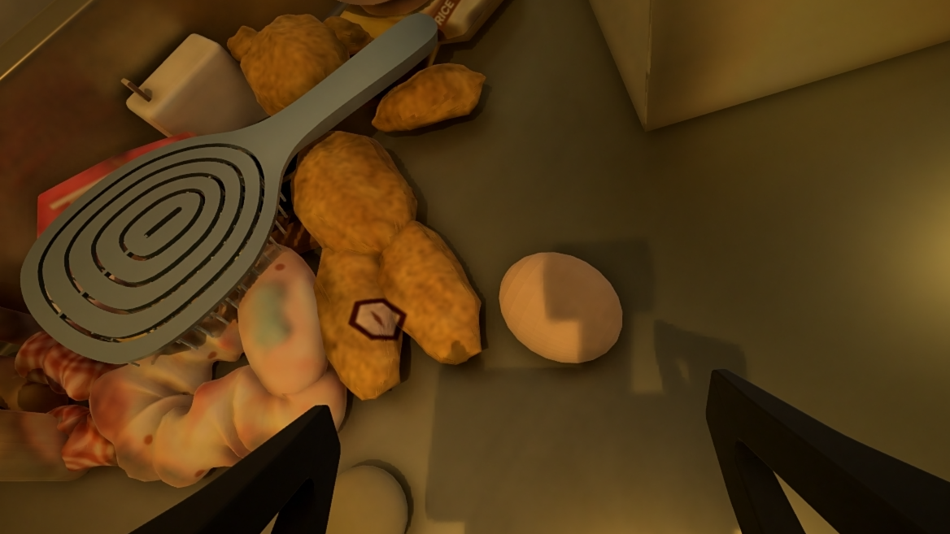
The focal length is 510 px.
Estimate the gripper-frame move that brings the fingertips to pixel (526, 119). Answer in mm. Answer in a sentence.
In the tool frame, the offset from the fingertips to pixel (526, 119) is 9 millimetres to the right, 15 millimetres up and 216 millimetres forward.
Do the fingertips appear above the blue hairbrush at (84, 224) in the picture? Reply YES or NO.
NO.
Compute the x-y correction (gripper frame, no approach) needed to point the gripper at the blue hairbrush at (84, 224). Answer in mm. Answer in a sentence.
In the gripper's frame, pointing the fingers straight at the blue hairbrush at (84, 224) calls for a shift of 193 millimetres to the left and 12 millimetres down.
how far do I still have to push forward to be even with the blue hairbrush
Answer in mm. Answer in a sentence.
Ignoring sideways offset, the blue hairbrush is ahead of the fingertips along the tool axis by 132 millimetres.
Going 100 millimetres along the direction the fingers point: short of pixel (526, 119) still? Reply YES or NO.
YES
